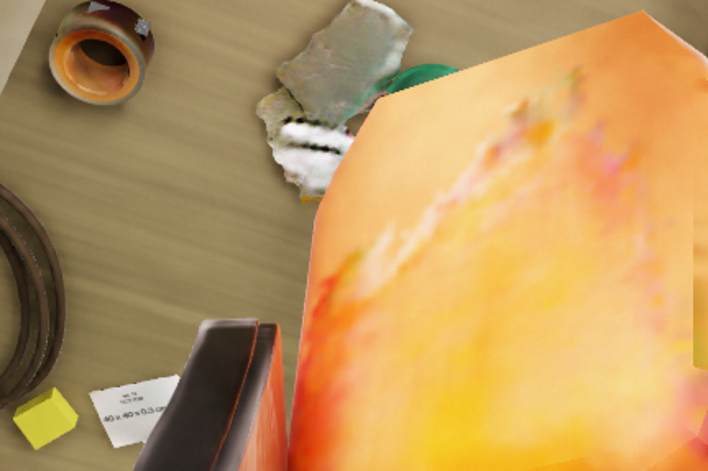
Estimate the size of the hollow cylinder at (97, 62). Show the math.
True span: about 4.7 cm
Opposite edges: (80, 100), (124, 5)
Span in pixels = sqrt((124 - 80)^2 + (100 - 5)^2) = 105 px
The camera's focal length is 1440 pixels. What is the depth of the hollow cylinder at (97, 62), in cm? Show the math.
Depth = focal length * true span / span in pixels = 1440 * 4.7 / 105 = 64.5 cm
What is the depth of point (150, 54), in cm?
64.7
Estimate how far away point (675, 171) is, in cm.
14.0
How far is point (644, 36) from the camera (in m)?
0.153
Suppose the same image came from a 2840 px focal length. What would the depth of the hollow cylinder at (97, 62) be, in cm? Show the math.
Depth = focal length * true span / span in pixels = 2840 * 4.7 / 105 = 127.1 cm
